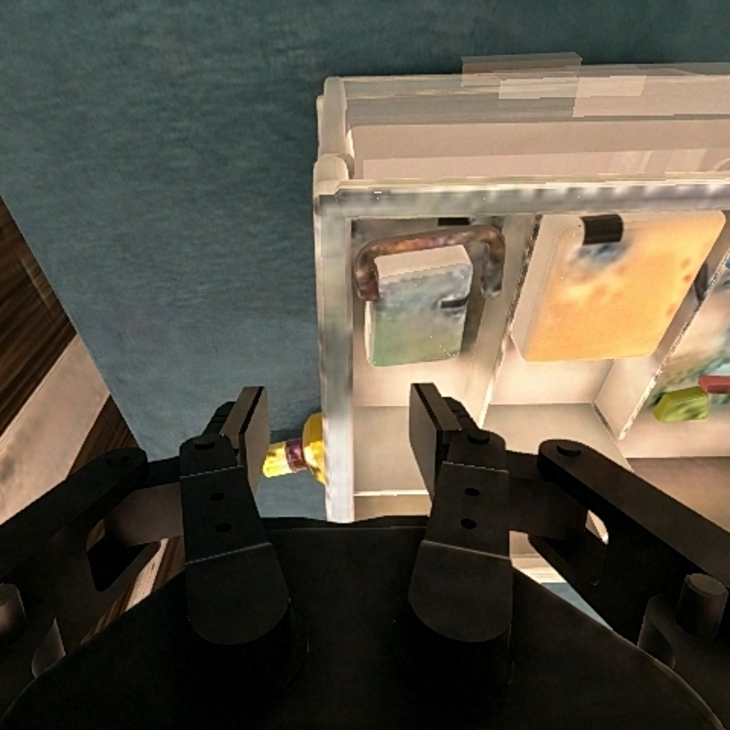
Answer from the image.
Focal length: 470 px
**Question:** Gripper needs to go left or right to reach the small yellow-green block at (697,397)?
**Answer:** Confirmed: right.

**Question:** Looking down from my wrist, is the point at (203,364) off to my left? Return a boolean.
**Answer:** True

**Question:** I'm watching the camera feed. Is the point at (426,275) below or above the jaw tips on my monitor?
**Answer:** The point at (426,275) appears above the jaw tips in the photo.

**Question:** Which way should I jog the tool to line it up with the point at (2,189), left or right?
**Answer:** That's left.

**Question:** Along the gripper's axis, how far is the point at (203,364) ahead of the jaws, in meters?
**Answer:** It's 0.269 meters.

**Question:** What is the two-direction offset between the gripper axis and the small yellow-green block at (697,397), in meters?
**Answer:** It's 0.150 meters to the right and 0.011 meters down in the gripper's frame.

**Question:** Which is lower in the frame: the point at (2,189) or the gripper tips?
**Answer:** The gripper tips are lower in the frame.

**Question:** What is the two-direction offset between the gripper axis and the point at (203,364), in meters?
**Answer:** The in-plane displacement from the gripper axis to the point at (203,364) amounts to 0.120 meters to the left and 0.072 meters down.

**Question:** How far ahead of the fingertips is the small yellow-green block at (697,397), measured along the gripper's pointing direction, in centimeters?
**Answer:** Roughly 4.4 centimeters.

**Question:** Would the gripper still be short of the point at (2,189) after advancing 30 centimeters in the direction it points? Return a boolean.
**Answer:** False

